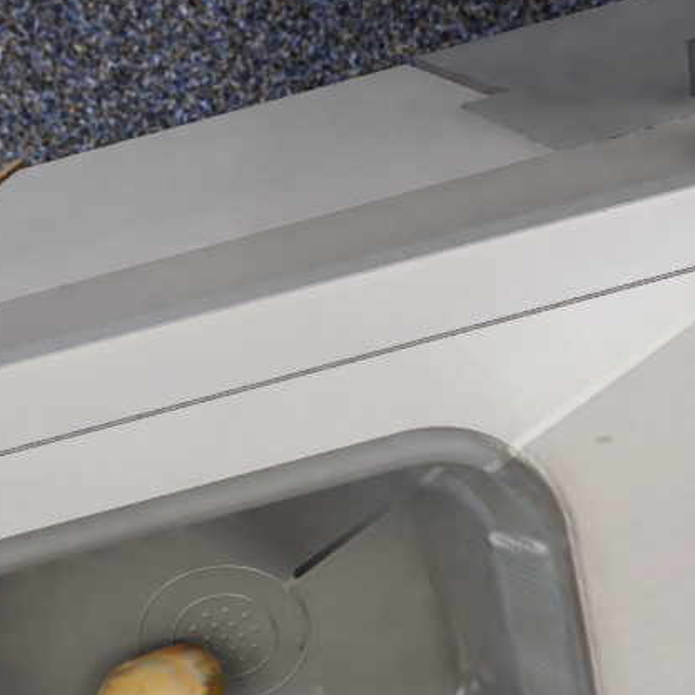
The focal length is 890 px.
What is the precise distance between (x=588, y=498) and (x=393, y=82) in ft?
1.35

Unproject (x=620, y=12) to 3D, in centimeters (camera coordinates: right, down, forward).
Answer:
(20.0, -24.6, 66.3)

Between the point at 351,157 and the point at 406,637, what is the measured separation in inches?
8.29

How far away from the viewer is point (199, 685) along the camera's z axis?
0.32m

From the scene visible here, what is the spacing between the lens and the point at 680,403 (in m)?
0.26

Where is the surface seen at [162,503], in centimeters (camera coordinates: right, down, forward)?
(-5.2, 4.4, 24.9)

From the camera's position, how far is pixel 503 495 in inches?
11.59

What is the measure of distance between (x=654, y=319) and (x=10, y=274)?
0.25 m

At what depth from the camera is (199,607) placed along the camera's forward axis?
1.085ft

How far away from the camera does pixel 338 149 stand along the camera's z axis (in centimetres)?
43.6

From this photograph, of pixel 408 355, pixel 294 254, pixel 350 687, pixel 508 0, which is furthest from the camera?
pixel 508 0

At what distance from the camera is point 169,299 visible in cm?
27.0

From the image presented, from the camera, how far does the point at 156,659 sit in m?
0.32

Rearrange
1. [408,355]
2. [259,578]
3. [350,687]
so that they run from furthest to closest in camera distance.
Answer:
[350,687], [259,578], [408,355]

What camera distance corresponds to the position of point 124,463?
247 mm

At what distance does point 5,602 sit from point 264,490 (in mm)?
135

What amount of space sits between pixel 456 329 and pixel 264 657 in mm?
202

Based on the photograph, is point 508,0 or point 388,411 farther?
point 508,0

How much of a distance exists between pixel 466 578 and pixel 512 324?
0.437 feet

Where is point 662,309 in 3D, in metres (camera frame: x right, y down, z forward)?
(0.087, -0.010, 0.250)

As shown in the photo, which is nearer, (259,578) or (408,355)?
(408,355)

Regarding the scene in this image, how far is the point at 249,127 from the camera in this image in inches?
22.90
